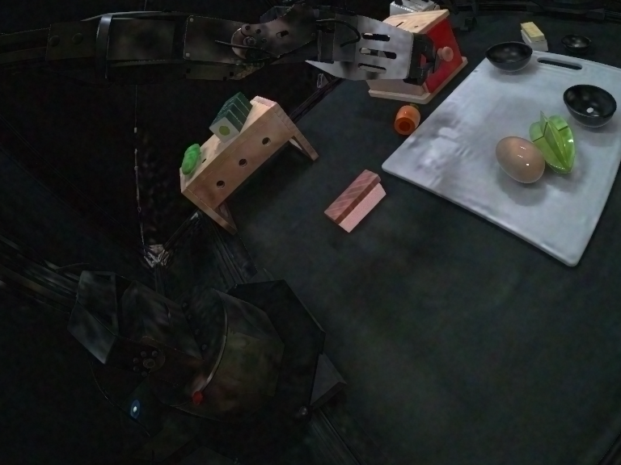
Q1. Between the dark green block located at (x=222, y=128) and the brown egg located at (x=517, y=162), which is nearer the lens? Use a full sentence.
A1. Of the brown egg located at (x=517, y=162) and the dark green block located at (x=222, y=128), the shallower in depth is the brown egg.

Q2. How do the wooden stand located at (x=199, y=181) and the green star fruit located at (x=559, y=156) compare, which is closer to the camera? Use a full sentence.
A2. From the camera's viewpoint, the closer of the wooden stand located at (x=199, y=181) and the green star fruit located at (x=559, y=156) is the green star fruit.

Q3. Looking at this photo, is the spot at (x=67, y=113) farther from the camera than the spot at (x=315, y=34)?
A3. yes

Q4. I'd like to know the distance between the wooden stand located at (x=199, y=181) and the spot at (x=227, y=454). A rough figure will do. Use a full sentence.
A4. distance from the wooden stand located at (x=199, y=181) to the spot at (x=227, y=454) is roughly 38cm

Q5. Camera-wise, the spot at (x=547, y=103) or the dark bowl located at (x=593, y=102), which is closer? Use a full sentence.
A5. Of the spot at (x=547, y=103) and the dark bowl located at (x=593, y=102), the shallower in depth is the dark bowl located at (x=593, y=102).

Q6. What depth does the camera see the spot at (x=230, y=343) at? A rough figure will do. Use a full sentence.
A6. The image puts the spot at (x=230, y=343) at a depth of 22cm.

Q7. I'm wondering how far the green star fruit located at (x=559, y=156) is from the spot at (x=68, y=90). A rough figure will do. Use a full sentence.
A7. The straight-line distance between the spot at (x=68, y=90) and the green star fruit located at (x=559, y=156) is 76cm.

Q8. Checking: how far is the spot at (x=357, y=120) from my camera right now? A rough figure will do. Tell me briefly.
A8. From the lens, the spot at (x=357, y=120) is about 51cm away.

